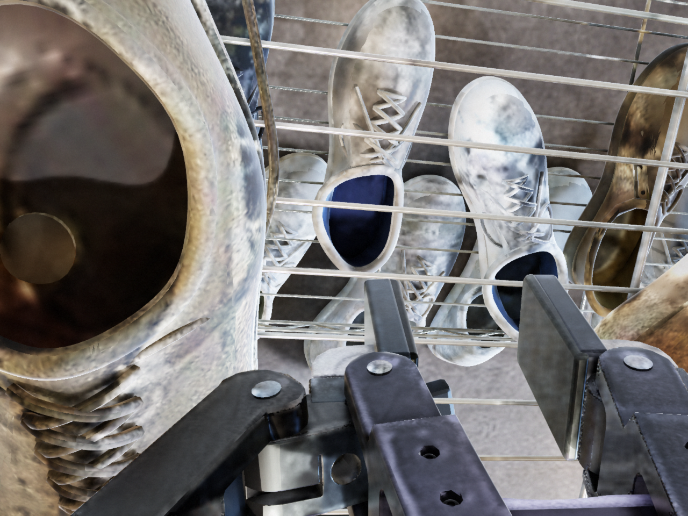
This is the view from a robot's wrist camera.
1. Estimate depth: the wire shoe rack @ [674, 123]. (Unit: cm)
34.0 cm
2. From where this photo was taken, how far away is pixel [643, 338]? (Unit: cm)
33.5 cm
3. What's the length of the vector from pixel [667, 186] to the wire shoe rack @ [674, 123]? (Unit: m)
0.429 m
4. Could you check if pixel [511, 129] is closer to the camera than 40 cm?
no
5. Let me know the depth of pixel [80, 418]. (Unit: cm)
21.7 cm
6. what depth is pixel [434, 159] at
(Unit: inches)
36.9 in
